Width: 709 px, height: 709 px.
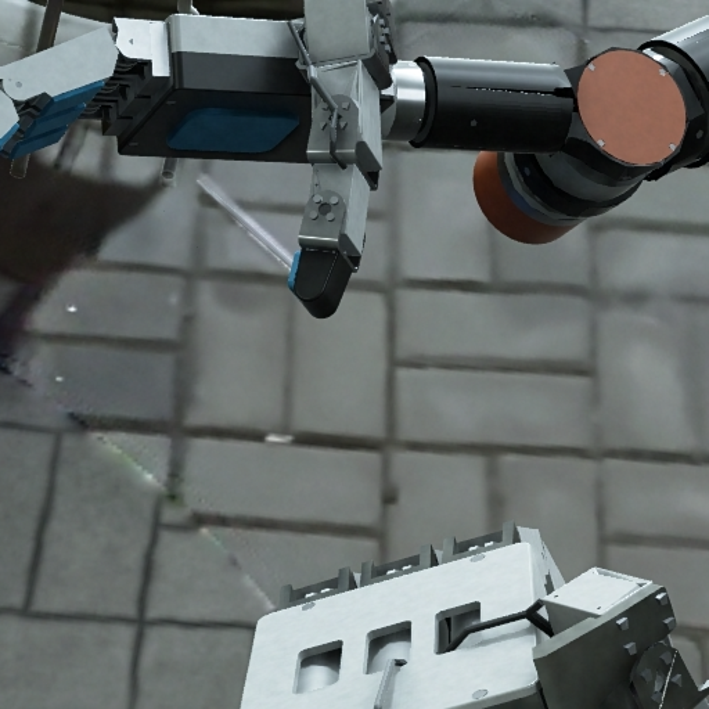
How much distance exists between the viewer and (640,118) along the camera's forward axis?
4.032 feet

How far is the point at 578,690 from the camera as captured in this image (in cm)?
71.0

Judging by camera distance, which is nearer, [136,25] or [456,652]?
[456,652]

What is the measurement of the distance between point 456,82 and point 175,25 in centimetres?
15.9

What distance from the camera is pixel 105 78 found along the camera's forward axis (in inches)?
42.65

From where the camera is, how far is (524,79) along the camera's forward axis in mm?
1193

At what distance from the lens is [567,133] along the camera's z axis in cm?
120.4

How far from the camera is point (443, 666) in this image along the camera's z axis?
739mm

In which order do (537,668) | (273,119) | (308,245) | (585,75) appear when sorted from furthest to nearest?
1. (585,75)
2. (273,119)
3. (308,245)
4. (537,668)

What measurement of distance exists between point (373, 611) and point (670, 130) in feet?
1.668

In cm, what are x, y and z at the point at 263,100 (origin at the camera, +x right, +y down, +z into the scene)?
(-4.3, -12.1, 111.4)

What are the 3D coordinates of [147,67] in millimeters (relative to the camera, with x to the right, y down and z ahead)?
(-98, -137, 1110)

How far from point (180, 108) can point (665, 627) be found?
47.6cm

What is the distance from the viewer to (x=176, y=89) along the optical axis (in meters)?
1.090

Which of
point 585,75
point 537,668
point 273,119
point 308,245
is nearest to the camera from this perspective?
point 537,668

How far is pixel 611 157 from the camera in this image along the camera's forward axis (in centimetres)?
121.6

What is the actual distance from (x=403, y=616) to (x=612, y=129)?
496mm

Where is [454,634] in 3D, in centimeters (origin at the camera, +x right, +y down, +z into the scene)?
(3.4, 9.4, 78.1)

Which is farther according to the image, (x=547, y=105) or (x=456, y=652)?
(x=547, y=105)

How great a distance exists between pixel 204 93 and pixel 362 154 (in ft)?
0.274

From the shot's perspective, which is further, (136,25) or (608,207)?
(608,207)

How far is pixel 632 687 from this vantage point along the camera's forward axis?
721 mm
